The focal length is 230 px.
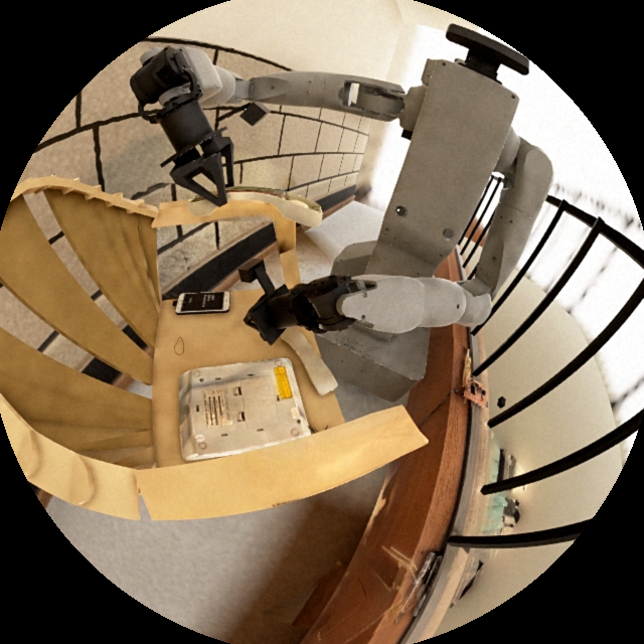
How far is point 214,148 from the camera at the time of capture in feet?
0.67

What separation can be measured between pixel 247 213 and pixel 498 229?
0.61m

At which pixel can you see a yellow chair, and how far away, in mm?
(103, 438), 171 mm

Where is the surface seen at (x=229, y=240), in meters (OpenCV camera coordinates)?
(-0.463, -0.408, 1.049)

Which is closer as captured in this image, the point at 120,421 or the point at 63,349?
the point at 120,421

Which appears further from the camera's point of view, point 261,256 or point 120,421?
point 261,256

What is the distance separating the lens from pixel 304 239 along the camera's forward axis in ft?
5.56

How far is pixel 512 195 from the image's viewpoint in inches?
14.01

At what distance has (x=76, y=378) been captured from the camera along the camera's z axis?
0.584ft

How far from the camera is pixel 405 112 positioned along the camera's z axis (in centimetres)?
35.0

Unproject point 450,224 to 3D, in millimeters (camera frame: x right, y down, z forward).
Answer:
(285, -215, 426)

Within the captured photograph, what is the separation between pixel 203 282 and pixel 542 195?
128.2 centimetres

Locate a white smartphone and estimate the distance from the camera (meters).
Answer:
(207, 298), 0.547 meters

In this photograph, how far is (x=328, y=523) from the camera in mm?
560

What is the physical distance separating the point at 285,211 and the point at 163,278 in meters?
0.73

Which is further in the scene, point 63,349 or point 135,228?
point 63,349

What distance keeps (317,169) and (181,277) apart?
1.29 metres

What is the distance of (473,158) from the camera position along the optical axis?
1.015ft

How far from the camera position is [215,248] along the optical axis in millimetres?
975

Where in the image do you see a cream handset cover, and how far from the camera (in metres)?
(319,380), 0.455 metres
